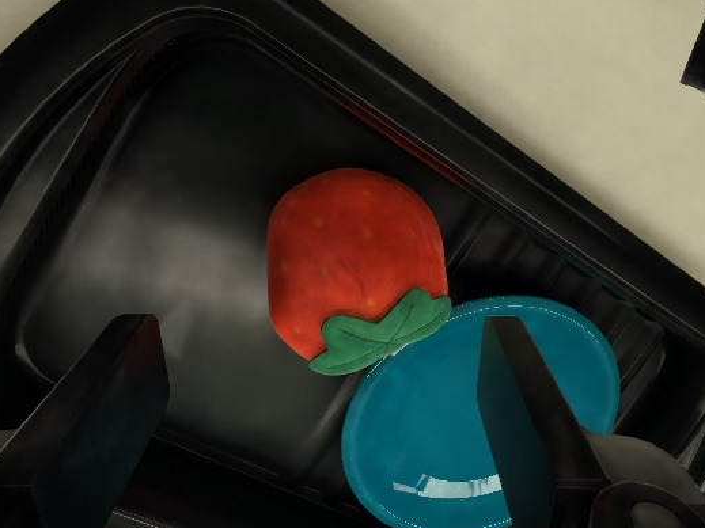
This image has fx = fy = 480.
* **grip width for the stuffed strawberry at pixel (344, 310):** 45 mm.
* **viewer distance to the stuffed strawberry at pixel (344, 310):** 113 mm.
